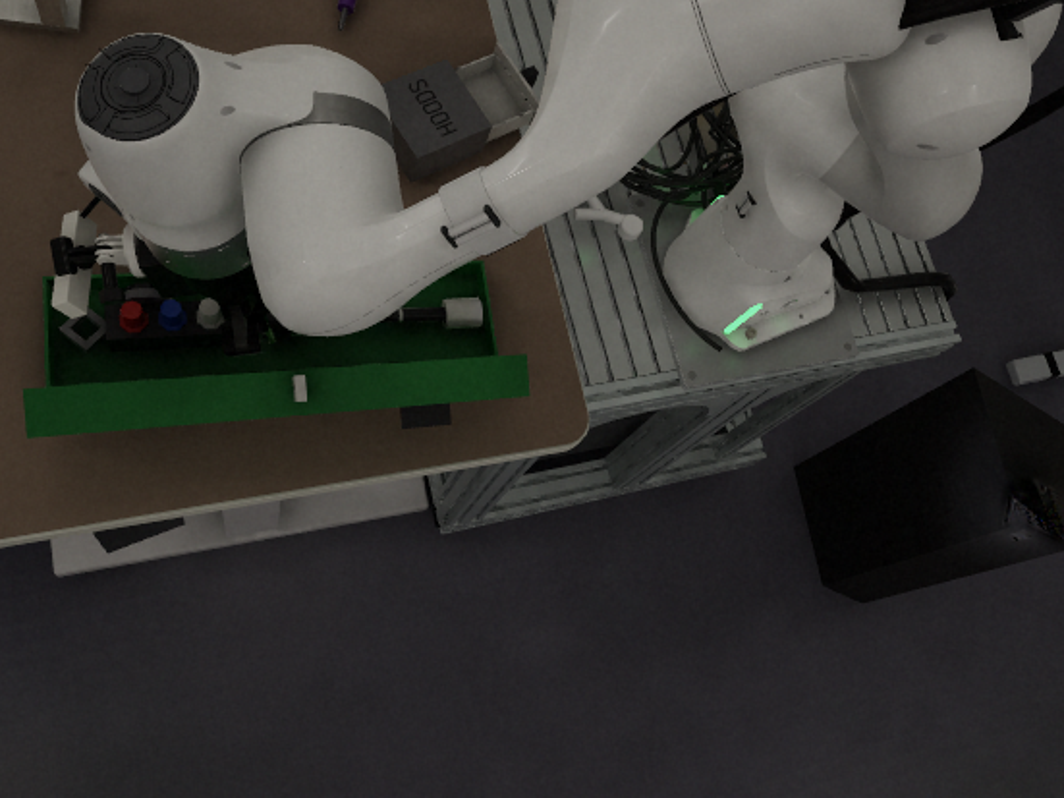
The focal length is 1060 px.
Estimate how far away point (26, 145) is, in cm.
94.4
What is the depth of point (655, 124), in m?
0.608
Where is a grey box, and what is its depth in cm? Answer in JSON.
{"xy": [458, 99], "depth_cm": 104.2}
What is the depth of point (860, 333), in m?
1.348
